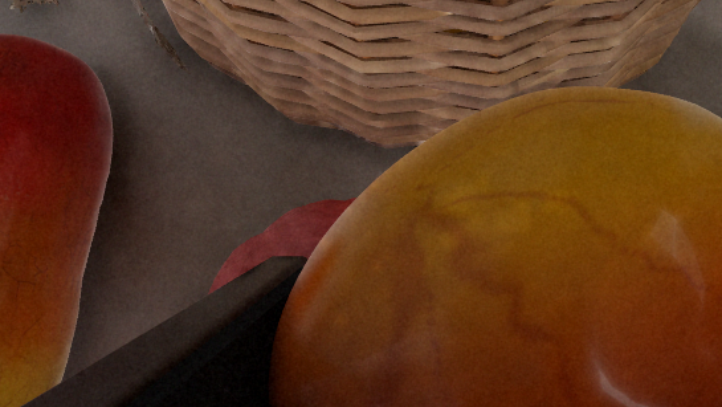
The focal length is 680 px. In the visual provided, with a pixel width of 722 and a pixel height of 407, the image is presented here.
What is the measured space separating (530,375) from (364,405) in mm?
12

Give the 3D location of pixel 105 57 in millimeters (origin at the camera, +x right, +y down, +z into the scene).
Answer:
(-74, -45, 237)

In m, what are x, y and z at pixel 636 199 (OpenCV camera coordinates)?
(0.019, 0.000, 0.043)

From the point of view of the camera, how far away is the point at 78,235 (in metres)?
0.18

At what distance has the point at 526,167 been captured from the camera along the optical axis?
4.7 centimetres

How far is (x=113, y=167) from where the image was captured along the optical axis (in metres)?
0.22

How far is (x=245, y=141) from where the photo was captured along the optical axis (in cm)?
22.1

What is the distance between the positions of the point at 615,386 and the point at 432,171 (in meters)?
0.02

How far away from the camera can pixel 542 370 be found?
0.04m

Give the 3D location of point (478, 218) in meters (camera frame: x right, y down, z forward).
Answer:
(0.008, 0.001, 0.046)

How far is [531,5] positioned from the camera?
0.404 feet

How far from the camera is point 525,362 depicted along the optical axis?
4.2cm

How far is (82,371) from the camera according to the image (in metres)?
0.05

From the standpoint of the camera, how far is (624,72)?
0.17m

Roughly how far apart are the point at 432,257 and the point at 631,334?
0.56 inches

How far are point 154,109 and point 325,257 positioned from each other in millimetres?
183
